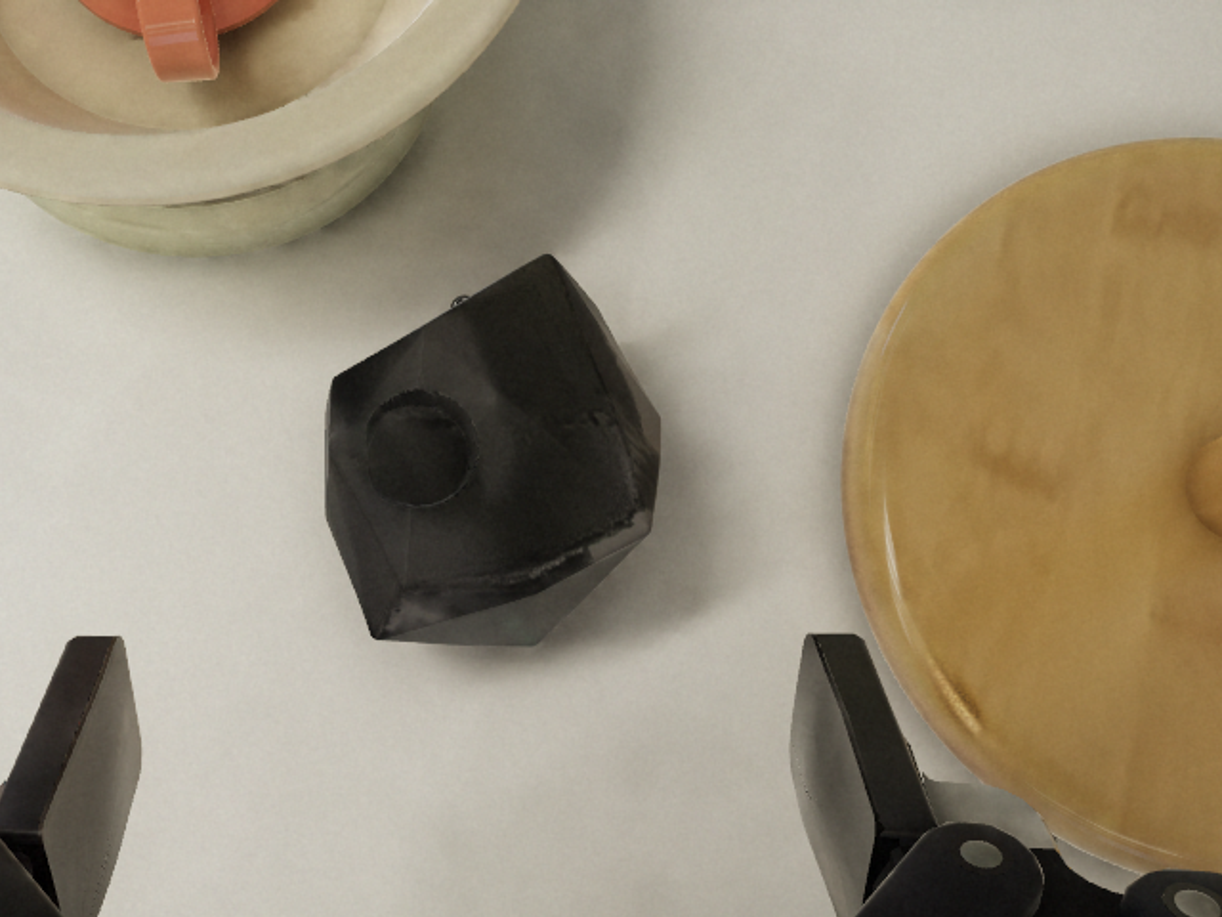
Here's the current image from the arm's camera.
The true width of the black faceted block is 2.6 inches.
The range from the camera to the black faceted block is 9.7 inches.
